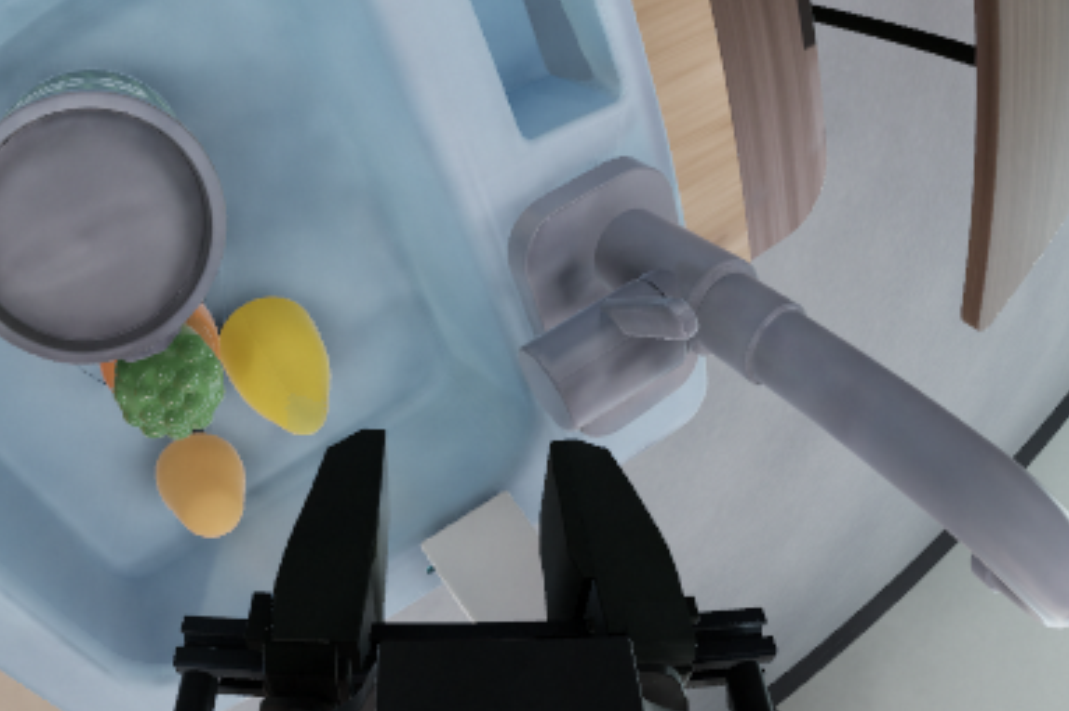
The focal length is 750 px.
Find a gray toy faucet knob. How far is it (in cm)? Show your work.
Pixel: (646, 347)
Endpoints: (586, 307), (637, 393)
Apparent span = √((637 − 586)² + (393 − 307)²) = 100 px
True span ≈ 2.4 cm
Distance = focal length × true span ÷ apparent span = 750 × 2.4 ÷ 100 = 18.0 cm
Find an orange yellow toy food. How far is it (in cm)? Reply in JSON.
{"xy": [216, 494], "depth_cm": 23.5}
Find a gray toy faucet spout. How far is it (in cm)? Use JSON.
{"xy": [771, 349], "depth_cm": 15.5}
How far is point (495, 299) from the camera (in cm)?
21.6
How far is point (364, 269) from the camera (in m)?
0.251
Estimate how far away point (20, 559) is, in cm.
20.8
